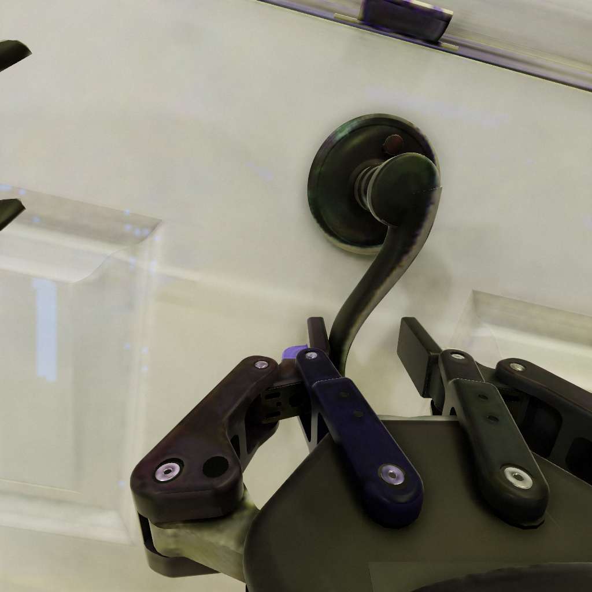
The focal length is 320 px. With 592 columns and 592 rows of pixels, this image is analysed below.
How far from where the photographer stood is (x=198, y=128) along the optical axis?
0.16 metres

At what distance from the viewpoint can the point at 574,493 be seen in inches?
2.73

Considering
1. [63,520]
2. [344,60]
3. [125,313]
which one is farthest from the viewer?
[63,520]

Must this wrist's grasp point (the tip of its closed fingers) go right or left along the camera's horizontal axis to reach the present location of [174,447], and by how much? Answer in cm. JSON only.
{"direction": "left", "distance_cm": 6.2}

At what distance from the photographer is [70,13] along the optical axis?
0.14 meters

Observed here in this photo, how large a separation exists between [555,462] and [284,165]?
0.16m

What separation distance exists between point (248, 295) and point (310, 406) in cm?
8.2

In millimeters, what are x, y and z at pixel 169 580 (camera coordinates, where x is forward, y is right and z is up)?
(260, -102, -229)

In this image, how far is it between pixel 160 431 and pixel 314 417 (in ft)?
0.52

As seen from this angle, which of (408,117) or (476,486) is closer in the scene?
(476,486)

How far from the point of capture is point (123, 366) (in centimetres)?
20.8

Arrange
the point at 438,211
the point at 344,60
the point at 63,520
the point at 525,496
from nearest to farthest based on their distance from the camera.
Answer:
1. the point at 525,496
2. the point at 344,60
3. the point at 438,211
4. the point at 63,520

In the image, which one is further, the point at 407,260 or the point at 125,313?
the point at 125,313

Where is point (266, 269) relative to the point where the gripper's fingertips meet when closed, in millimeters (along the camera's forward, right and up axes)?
(10, -49, 34)

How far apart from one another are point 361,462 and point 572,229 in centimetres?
18.1

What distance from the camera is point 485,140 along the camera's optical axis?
0.515ft

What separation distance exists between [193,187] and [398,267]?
0.360ft

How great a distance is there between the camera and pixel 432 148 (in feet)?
0.50

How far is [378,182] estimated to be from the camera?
0.11 m

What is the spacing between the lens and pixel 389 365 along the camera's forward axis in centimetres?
19.7

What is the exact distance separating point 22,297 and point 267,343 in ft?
0.47

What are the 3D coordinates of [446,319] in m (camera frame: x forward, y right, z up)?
(0.186, 0.086, -0.014)

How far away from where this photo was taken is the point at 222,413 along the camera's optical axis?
0.09 meters

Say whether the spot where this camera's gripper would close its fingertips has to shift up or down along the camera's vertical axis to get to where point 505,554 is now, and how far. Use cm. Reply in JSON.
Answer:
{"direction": "down", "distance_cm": 2.7}

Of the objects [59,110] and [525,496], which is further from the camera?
[59,110]

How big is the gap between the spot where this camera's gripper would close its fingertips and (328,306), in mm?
26

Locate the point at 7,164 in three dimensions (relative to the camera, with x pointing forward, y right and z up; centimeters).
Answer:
(16.0, -14.3, 6.5)
